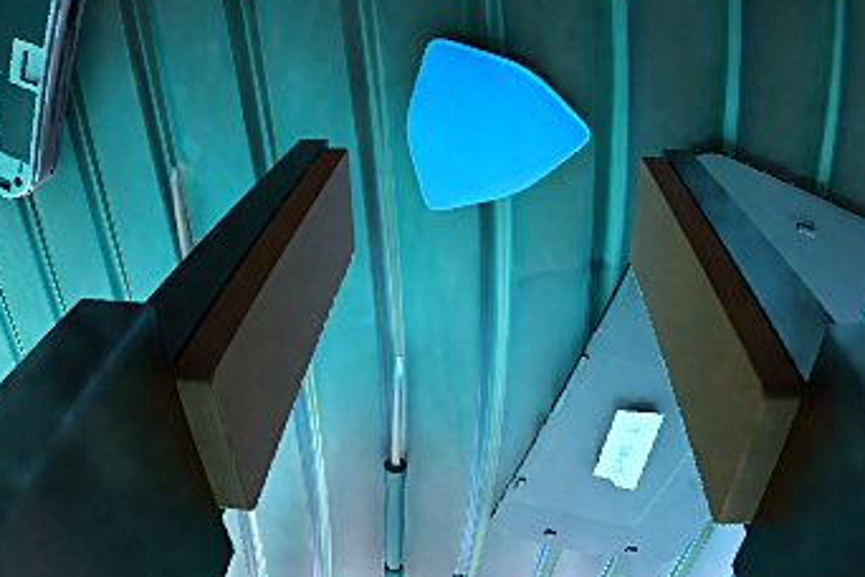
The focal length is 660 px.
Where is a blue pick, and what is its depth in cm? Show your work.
Pixel: (466, 135)
Edge pixels: (407, 133), (558, 95)
Size in the image = √((558 − 407)² + (133 − 95)²) = 156 px
Actual size ≈ 2.7 cm
Distance = focal length × actual size ÷ size in the image = 660 × 2.7 ÷ 156 = 11.4 cm
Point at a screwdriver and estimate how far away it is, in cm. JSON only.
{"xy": [393, 527], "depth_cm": 15.6}
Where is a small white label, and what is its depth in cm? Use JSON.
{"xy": [623, 441], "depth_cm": 14.3}
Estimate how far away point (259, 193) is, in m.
0.07
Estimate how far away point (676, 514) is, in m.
0.16
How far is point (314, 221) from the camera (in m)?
0.07
